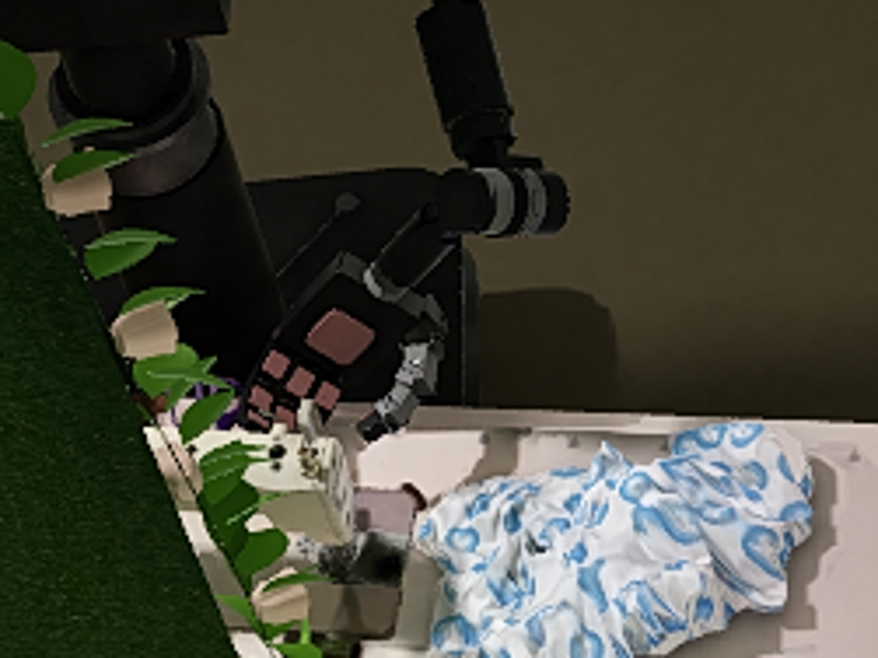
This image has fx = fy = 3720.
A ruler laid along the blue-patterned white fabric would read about 0.42 metres.
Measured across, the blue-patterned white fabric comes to 0.22 metres.
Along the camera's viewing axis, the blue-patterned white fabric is 3.85 metres out.
